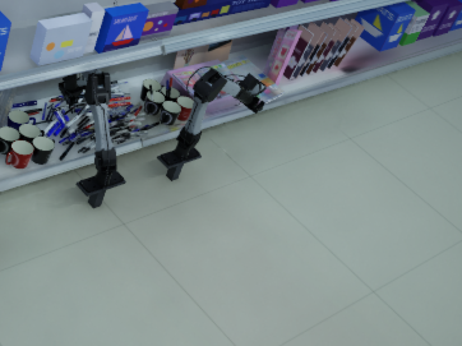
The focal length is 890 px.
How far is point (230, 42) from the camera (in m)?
4.768
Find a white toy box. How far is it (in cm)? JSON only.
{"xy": [77, 28], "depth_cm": 347.2}
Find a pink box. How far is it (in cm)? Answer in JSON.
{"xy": [281, 55], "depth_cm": 467.5}
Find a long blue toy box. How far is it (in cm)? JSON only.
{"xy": [213, 5], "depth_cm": 411.1}
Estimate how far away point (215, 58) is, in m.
4.722
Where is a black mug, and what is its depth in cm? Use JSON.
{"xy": [155, 106], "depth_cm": 419.9}
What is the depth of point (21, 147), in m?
3.708
